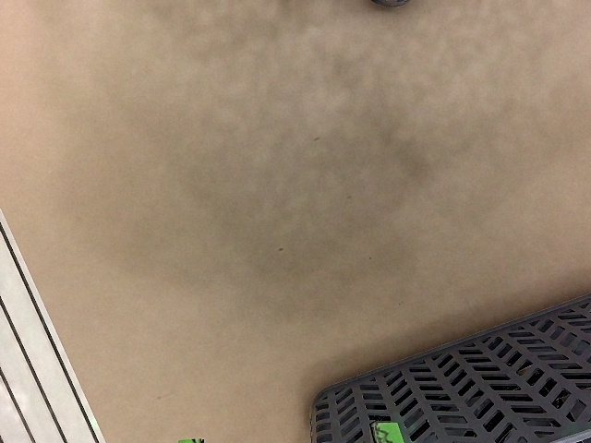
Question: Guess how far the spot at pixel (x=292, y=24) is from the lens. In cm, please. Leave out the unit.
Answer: 30.3

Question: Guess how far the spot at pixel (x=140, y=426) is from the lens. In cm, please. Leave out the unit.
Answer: 33.7

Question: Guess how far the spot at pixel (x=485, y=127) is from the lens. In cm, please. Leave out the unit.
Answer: 31.7

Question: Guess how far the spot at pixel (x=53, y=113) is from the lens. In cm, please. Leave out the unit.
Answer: 30.5

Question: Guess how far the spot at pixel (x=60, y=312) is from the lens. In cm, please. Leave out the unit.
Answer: 32.4

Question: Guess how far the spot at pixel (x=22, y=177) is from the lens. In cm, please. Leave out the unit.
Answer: 31.0

